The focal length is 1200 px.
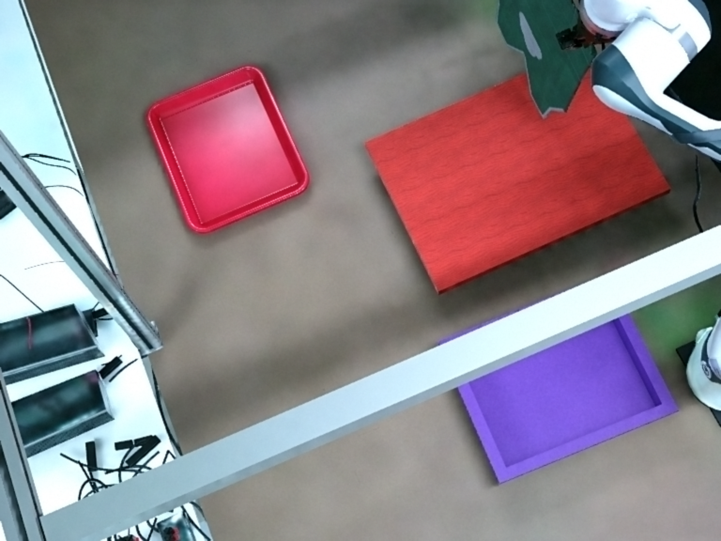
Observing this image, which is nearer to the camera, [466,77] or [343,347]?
[343,347]

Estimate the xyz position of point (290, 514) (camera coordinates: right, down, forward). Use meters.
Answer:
(-0.130, 0.454, 2.236)

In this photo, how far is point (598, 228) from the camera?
2.390 meters

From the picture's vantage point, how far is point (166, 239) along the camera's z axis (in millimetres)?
2480

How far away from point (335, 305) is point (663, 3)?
3.296 ft

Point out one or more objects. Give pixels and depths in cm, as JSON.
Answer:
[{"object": "red tray", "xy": [230, 152], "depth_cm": 253.8}, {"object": "power supply", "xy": [54, 414], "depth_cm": 230.9}, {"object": "board", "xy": [511, 198], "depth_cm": 235.3}]

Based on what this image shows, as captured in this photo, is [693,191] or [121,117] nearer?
[693,191]

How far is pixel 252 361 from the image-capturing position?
2359 millimetres

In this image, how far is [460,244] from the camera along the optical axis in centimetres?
232.7

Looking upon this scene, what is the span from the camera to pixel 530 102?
2.430m

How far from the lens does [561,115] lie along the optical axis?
94.96 inches

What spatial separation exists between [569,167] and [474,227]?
0.226 m

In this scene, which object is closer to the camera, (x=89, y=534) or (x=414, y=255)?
(x=89, y=534)

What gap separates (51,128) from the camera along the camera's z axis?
8.589 feet

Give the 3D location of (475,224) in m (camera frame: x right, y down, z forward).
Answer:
(0.225, -0.091, 2.341)

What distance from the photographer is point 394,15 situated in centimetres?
263.1

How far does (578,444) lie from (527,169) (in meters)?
0.558

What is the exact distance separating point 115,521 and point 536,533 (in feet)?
4.239
